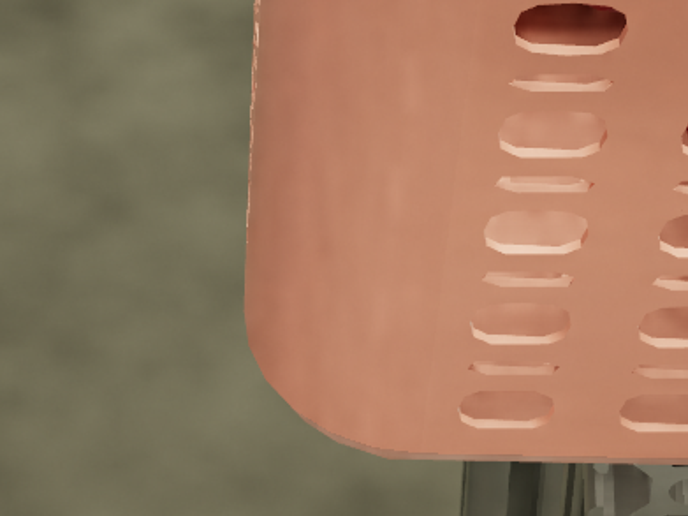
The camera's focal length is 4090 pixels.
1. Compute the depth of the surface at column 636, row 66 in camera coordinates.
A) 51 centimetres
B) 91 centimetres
A) 51 centimetres
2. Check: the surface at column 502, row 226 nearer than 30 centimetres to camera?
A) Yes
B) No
B) No
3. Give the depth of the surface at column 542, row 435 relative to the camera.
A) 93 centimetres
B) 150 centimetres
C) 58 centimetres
C) 58 centimetres
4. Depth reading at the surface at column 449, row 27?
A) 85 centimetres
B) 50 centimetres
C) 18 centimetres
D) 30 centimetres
B) 50 centimetres
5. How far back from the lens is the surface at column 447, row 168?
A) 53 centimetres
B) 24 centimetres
A) 53 centimetres
